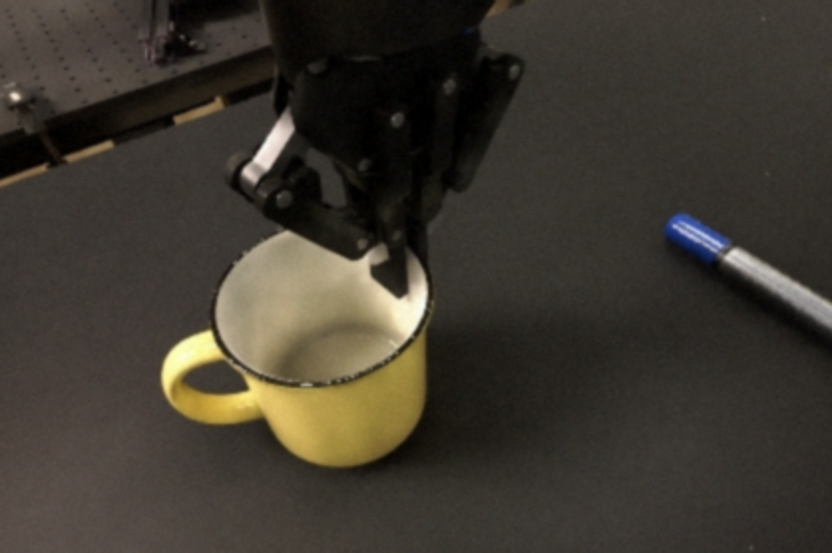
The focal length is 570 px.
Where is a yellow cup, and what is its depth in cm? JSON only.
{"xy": [341, 345], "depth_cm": 31.9}
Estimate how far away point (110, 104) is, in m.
0.551
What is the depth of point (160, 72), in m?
0.577
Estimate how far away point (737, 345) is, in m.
0.310
